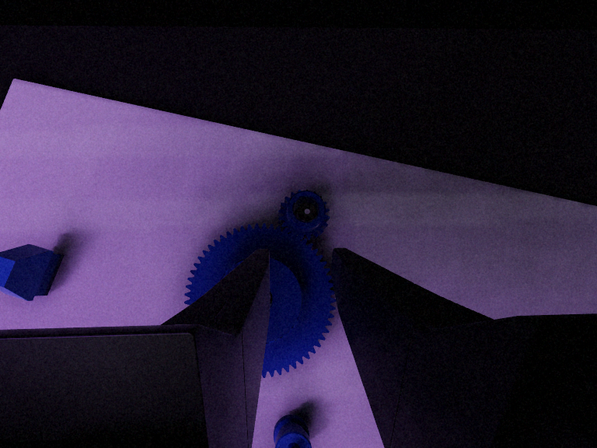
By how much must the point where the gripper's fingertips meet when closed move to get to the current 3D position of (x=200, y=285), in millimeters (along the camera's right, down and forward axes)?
(-41, 12, 21)

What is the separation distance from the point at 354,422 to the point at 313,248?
75mm

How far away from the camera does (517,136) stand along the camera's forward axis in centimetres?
17.1

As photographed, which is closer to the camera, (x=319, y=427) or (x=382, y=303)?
(x=382, y=303)

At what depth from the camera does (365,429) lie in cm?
13.5

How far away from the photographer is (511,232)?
0.507ft

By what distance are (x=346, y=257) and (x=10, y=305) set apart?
0.145m

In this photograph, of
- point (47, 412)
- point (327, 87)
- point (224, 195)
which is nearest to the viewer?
point (47, 412)

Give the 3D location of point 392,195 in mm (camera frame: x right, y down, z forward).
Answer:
(44, -13, 153)

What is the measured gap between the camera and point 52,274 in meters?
0.133

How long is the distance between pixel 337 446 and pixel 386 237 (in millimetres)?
91

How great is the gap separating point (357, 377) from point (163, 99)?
16.2 cm

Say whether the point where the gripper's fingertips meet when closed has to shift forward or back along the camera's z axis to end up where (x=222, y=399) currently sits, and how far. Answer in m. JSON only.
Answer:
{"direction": "back", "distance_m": 0.065}

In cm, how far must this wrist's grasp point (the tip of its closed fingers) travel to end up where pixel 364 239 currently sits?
5.0

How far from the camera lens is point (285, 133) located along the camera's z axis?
0.531 ft

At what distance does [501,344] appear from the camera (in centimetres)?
4.0

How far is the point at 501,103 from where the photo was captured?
17.4cm

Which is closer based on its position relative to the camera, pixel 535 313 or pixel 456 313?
pixel 456 313

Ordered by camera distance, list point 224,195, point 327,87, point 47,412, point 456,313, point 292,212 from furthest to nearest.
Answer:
point 327,87
point 224,195
point 292,212
point 456,313
point 47,412

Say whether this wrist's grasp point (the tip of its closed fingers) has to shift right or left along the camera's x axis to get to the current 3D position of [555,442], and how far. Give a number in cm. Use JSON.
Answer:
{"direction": "right", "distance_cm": 2.8}

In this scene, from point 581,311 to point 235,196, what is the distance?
0.544 ft

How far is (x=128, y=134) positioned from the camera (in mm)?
149

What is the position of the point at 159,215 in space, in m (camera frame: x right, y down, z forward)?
(-0.064, -0.004, 0.144)

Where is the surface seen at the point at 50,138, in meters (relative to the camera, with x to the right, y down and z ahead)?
(-0.118, -0.040, 0.146)

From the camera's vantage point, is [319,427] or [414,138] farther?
[414,138]

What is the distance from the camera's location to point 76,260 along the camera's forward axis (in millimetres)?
138
